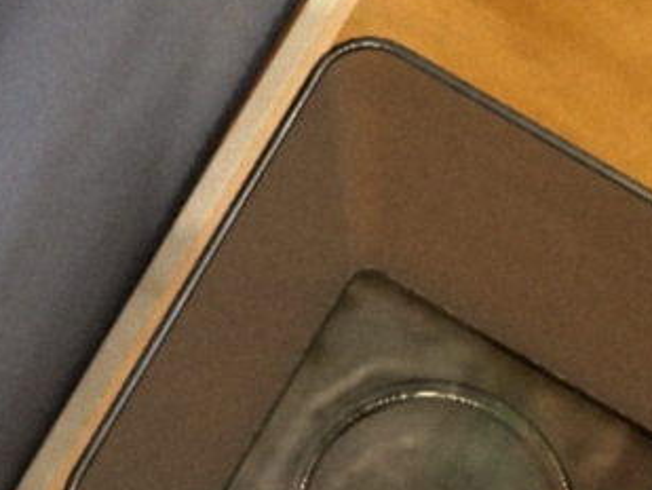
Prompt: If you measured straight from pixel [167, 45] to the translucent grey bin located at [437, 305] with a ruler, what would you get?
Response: approx. 0.36 m

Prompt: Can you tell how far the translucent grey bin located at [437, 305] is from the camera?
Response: approx. 2.09 m

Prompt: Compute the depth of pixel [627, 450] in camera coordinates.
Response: approx. 2.09 m

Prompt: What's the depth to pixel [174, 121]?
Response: approx. 1.92 m

